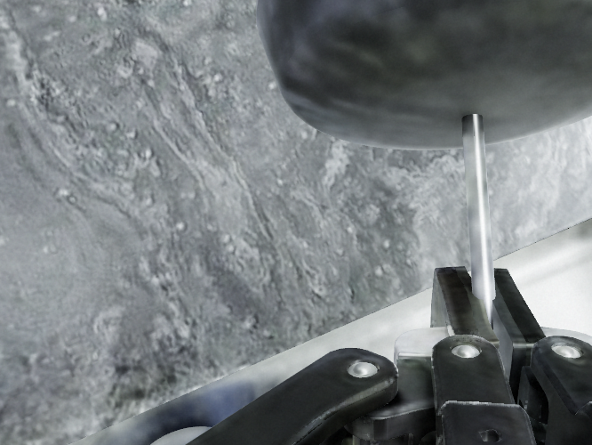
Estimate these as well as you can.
If I drew a straight line from pixel 199,315 to pixel 399,44, how long would it be, in cm? Format: JSON
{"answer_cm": 16.8}
Tell me the distance between the camera and pixel 536,185. Use cm. Format: JSON
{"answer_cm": 27.3}
Which is farther out, pixel 355,382 or pixel 41,440? Format: JSON
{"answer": "pixel 41,440"}
camera-to-pixel 199,315 minus camera-to-pixel 399,44, in cm? Format: JSON
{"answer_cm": 14.2}
What's the camera depth reading for pixel 209,80, in cm? Format: JSON
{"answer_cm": 28.7}
what is distance of pixel 531,264 to the camera
Use cm. Format: JSON
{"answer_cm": 40.8}
Determine the distance from pixel 41,440 to pixel 355,382. Use cm. Format: JSON
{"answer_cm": 20.5}
